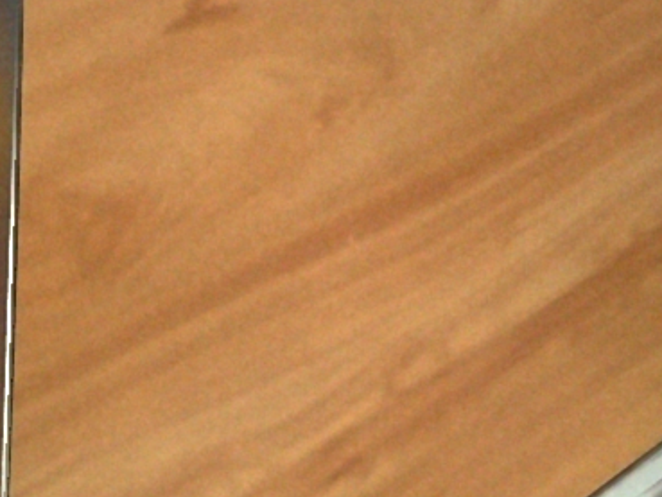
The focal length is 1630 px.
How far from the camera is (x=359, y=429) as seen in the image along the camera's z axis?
19.22 inches

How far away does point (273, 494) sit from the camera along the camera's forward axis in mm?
468

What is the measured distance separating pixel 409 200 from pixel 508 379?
0.242 ft

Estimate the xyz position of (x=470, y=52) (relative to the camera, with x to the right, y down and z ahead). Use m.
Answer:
(0.043, -0.061, 0.509)

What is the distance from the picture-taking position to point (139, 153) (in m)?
0.43

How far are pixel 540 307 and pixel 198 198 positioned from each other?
0.14 m

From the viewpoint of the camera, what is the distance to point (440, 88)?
502 mm

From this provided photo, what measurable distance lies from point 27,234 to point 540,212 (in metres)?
0.19

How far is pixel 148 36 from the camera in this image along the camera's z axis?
0.43 m

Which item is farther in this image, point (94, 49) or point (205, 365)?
point (205, 365)

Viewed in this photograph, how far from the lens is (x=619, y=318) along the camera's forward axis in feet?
1.85

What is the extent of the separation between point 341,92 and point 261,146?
3.4cm

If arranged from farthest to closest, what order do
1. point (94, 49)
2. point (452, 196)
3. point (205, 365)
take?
1. point (452, 196)
2. point (205, 365)
3. point (94, 49)

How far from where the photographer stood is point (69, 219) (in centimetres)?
41.7

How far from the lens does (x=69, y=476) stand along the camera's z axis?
422 millimetres

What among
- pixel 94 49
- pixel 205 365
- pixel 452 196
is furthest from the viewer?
pixel 452 196

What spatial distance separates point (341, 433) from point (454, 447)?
48 millimetres

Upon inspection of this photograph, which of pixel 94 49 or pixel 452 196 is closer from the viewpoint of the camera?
pixel 94 49

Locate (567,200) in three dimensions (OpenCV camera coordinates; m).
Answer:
(0.078, -0.016, 0.543)

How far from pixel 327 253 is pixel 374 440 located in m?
0.06

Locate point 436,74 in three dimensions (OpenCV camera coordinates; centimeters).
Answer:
(3.2, -5.3, 50.0)

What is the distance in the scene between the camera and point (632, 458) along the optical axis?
573mm
